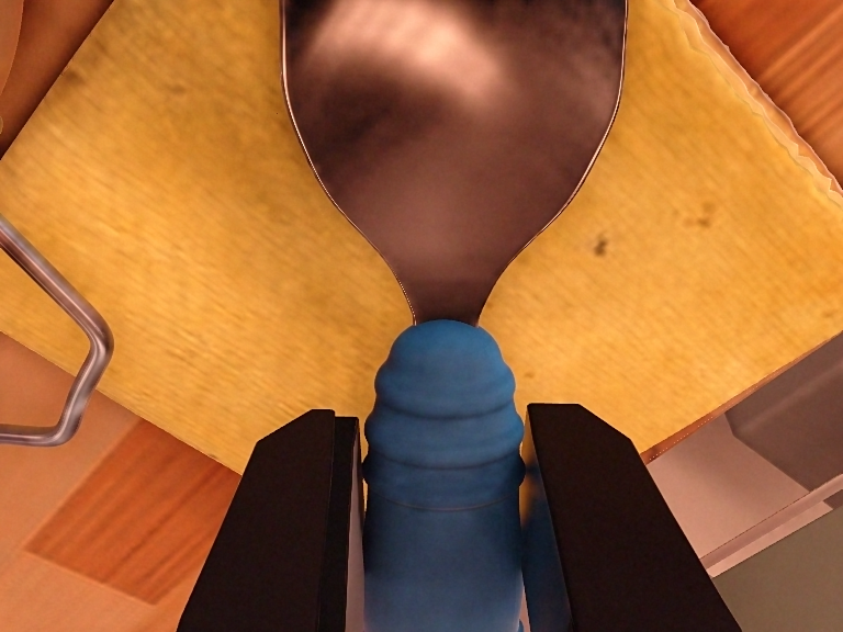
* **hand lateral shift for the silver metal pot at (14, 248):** left 4.8 cm
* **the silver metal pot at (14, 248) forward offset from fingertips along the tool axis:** 0.7 cm
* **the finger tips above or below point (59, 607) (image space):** above
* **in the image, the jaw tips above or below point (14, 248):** below
